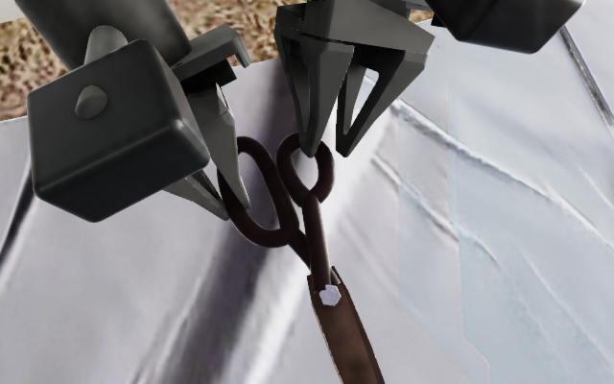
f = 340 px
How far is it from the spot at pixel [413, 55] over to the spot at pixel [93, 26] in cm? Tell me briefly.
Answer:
15.1 cm or so.
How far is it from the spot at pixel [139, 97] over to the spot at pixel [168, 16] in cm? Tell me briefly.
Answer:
8.7 cm or so.
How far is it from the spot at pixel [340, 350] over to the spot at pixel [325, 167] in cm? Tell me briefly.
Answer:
11.3 cm or so.
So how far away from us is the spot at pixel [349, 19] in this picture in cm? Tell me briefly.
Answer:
15.7 cm from the camera.
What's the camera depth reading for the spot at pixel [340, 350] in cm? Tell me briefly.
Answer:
Close to 18.9 cm.
